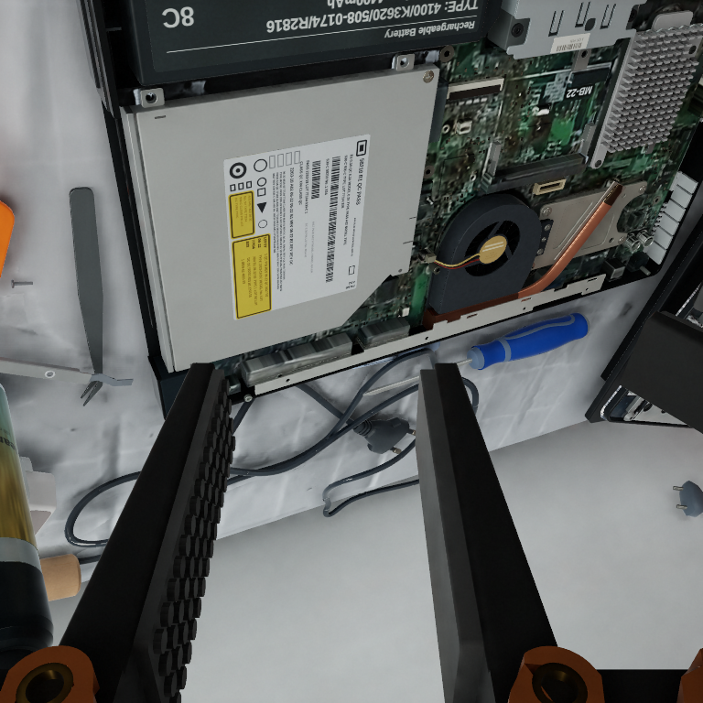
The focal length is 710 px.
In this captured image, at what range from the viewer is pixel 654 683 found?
0.084 metres

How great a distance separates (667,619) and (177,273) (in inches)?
18.95

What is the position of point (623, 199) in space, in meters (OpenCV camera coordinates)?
(0.160, -0.090, 0.417)

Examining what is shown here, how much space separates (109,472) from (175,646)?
31.8cm

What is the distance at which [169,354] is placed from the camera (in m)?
0.330

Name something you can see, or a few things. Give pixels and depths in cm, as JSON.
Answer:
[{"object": "blue screwdriver", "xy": [524, 341], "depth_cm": 47.0}, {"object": "dark grey tweezers", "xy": [79, 202], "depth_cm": 27.9}, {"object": "black power cord", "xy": [390, 435], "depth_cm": 47.8}, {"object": "black cooling fan", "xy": [512, 239], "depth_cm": 38.9}, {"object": "silver disc drive", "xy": [250, 242], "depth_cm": 30.7}]

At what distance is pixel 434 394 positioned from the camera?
13.3 centimetres

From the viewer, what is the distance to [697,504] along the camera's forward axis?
0.625 meters

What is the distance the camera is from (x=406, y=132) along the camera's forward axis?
30.6cm

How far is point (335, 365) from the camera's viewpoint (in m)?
0.386

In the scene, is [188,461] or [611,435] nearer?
[188,461]

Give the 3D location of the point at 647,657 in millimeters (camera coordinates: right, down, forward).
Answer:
(222, 230, 533)

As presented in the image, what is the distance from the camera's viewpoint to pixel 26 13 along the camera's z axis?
0.229 m

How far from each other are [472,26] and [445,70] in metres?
0.028

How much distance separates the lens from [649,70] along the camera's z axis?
0.351 m

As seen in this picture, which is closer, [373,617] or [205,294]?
[205,294]

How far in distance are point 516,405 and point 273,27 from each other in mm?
382

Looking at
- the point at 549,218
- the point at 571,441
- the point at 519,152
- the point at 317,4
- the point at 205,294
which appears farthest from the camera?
the point at 571,441
